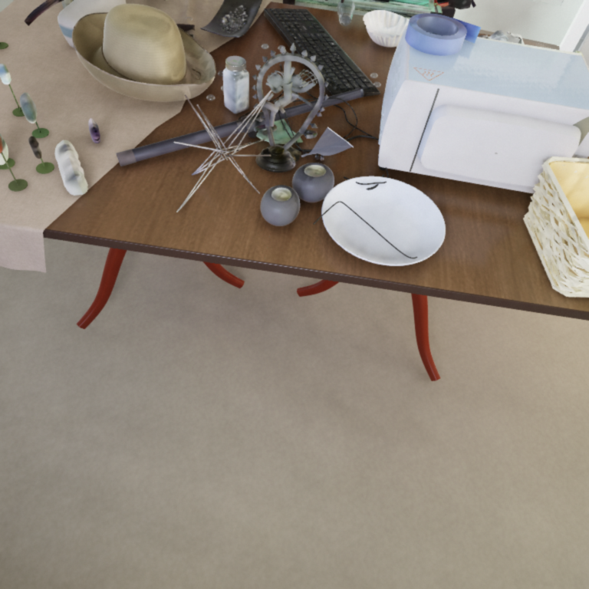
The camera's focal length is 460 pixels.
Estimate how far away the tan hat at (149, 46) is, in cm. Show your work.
Actual size ≈ 20.1 cm
Opposite edges: (110, 88), (174, 21)
Size in the image = sqrt((174 - 110)^2 + (88 - 21)^2) = 93 px
Distance from the camera = focal length * actual size / size in the image = 460 * 20.1 / 93 = 99.4 cm
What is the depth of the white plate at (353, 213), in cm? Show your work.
Actual size ≈ 22.3 cm
Opposite edges: (326, 195), (440, 246)
Size in the image = sqrt((440 - 326)^2 + (246 - 195)^2) = 125 px
Distance from the camera = focal length * actual size / size in the image = 460 * 22.3 / 125 = 82.1 cm
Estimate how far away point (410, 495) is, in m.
1.307
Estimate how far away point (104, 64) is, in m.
1.000
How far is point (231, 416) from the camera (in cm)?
140.2
